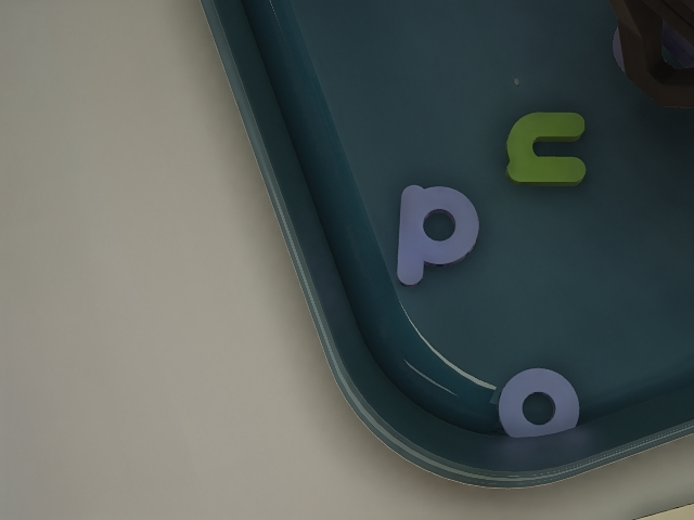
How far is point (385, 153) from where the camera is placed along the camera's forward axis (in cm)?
47.9

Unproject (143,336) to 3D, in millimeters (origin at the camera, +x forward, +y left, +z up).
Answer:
(476, 66, -25)

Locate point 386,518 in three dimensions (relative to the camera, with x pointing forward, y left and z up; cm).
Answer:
(46.5, -1.2, -8.2)

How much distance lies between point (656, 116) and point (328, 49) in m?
0.109

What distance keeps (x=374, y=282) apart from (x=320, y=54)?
0.255 feet

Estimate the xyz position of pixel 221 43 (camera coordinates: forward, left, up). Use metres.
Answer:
(0.426, 0.036, 0.062)

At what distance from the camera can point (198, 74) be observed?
48.8 centimetres

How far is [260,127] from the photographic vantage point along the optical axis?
16.88 inches

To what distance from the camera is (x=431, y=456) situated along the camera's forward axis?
1.337 ft

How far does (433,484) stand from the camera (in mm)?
466

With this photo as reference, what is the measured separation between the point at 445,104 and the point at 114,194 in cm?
11.2

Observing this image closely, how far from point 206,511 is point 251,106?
13.2 centimetres

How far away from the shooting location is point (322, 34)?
48.5cm

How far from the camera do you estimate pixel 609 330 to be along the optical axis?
0.468m

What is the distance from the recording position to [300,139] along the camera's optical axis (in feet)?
1.554

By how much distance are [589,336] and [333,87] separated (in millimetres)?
115

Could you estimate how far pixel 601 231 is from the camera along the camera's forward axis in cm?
47.3

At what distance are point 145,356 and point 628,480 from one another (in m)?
0.158
